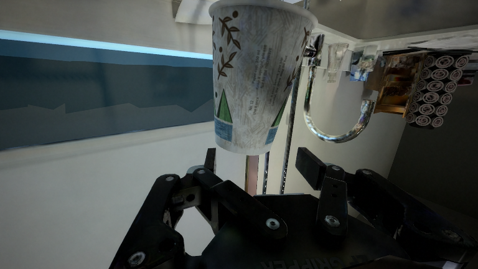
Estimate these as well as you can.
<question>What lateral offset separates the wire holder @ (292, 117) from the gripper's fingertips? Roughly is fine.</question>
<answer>5 centimetres to the right</answer>
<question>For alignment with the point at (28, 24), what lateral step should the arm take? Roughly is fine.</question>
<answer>33 centimetres to the left</answer>
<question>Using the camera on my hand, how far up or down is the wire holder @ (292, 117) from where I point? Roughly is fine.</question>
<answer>2 centimetres up</answer>
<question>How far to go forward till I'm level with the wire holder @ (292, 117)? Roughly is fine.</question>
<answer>around 5 centimetres</answer>
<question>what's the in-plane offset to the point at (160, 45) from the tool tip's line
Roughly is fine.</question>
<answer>16 centimetres to the left, then 13 centimetres up</answer>
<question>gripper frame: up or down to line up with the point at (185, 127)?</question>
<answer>down</answer>
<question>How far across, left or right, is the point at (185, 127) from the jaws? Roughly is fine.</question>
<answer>15 centimetres to the left</answer>
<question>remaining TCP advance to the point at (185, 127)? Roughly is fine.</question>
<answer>around 40 centimetres</answer>
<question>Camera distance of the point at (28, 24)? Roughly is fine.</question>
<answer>around 27 centimetres</answer>
